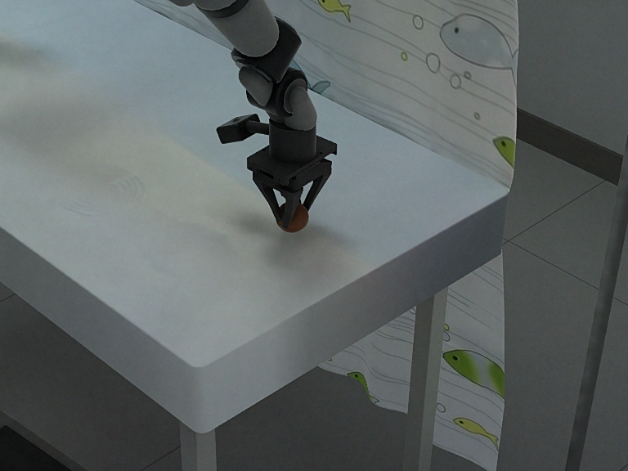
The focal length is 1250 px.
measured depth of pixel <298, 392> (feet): 8.0
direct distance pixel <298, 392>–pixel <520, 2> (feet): 4.0
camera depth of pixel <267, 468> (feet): 7.5
